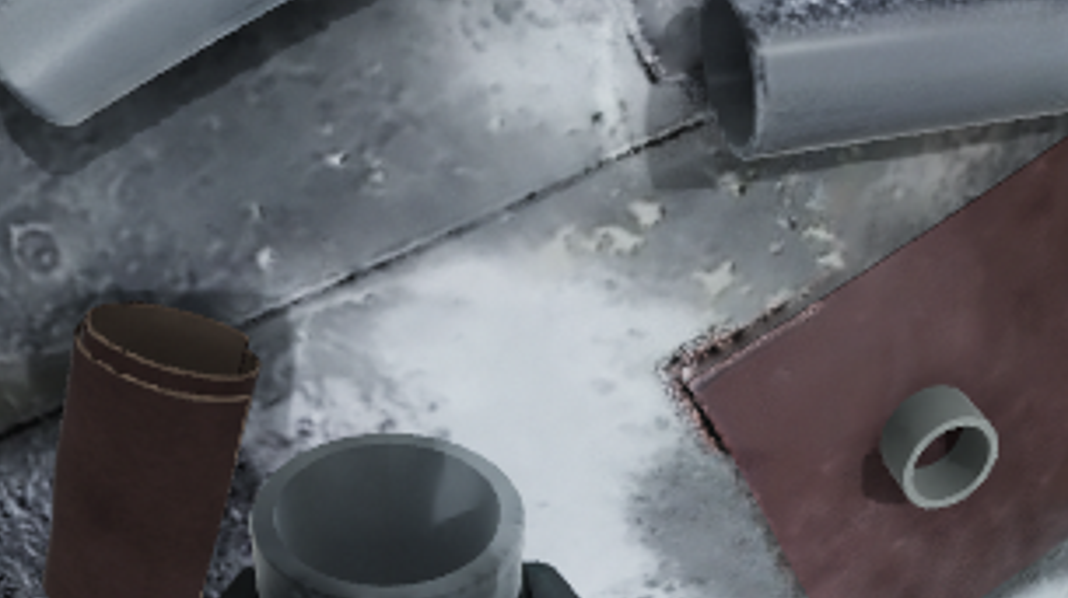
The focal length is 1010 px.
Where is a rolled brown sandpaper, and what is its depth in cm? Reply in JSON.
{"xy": [180, 431], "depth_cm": 15.8}
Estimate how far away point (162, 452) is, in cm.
16.0
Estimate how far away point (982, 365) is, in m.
0.177
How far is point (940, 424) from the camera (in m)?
0.169
